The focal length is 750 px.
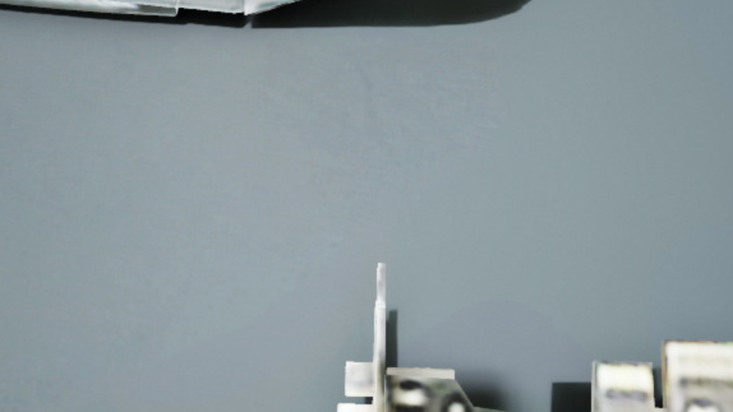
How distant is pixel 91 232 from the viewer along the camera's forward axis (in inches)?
7.13

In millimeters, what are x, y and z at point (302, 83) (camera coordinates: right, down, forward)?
(-17, -33, 200)

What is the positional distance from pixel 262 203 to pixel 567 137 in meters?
0.080

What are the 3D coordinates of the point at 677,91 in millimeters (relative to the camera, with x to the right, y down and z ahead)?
(82, -30, 198)

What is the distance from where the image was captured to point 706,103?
0.643 feet

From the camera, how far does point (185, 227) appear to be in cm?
18.2

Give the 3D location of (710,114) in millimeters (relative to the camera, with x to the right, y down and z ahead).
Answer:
(90, -24, 194)

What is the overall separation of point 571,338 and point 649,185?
4.6cm

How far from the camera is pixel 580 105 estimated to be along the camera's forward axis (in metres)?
0.196

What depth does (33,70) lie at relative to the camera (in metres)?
0.203

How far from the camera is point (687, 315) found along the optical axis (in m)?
0.171

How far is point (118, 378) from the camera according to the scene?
0.166m

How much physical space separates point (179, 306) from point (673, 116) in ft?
0.438

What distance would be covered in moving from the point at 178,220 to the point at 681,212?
0.123m

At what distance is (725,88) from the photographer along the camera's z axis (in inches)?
7.79

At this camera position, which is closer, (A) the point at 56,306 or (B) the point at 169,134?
(A) the point at 56,306

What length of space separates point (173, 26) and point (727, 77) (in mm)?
152

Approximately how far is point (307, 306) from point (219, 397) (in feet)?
0.091

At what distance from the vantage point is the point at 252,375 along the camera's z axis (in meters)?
0.166
